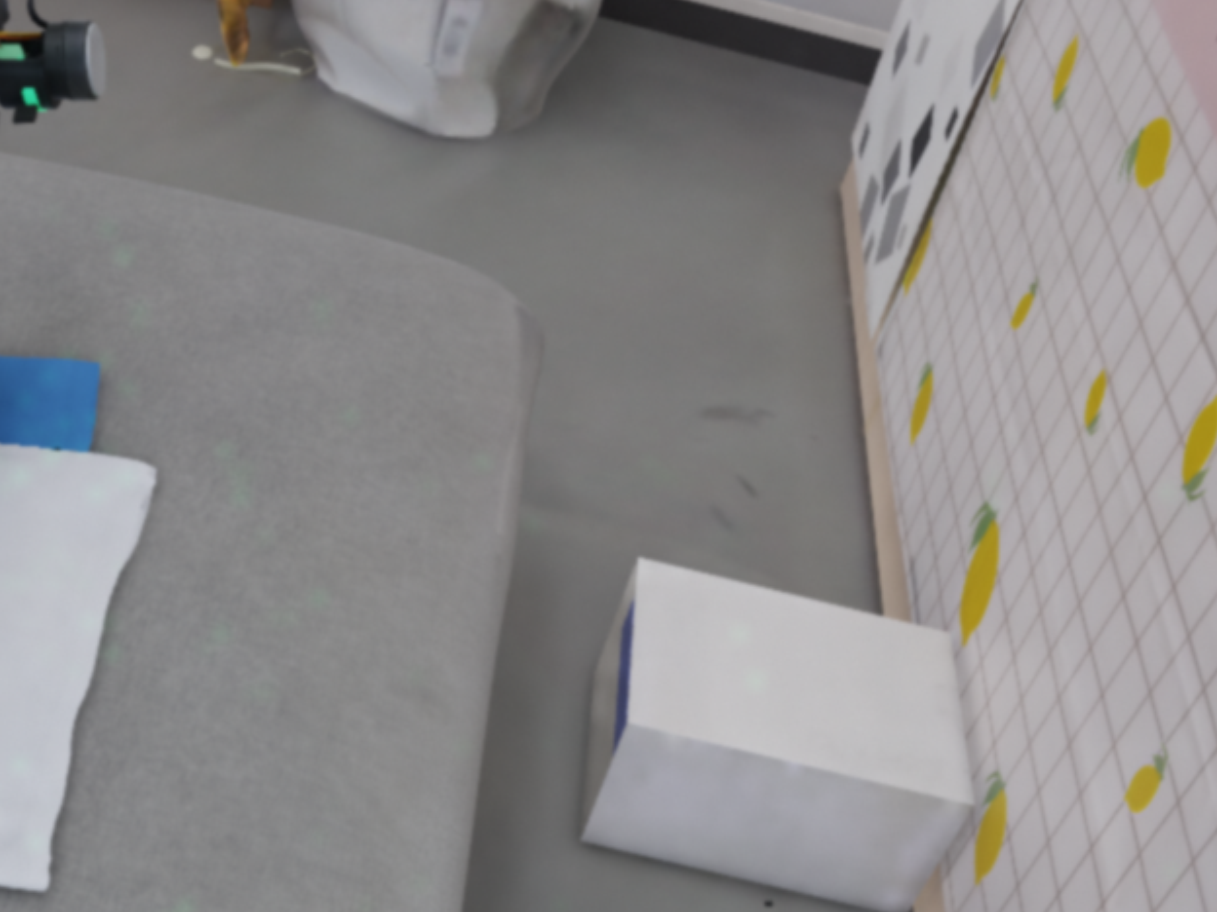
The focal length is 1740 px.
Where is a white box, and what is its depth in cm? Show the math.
Location: (753, 778)
Endpoints: (593, 695), (970, 784)
Span in pixels = sqrt((970 - 593)^2 + (784 - 695)^2) = 387 px
Real span: about 31.9 cm
Depth = focal length * real span / span in pixels = 1740 * 31.9 / 387 = 143.4 cm
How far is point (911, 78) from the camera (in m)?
2.07
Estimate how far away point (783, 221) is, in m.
2.33
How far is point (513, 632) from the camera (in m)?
1.61
